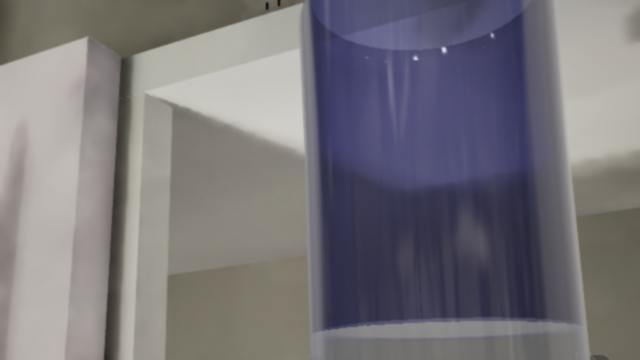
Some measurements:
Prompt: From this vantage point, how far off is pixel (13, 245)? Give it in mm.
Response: 247

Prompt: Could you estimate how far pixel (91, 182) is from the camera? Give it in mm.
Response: 248

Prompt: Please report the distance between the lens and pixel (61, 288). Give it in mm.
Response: 232

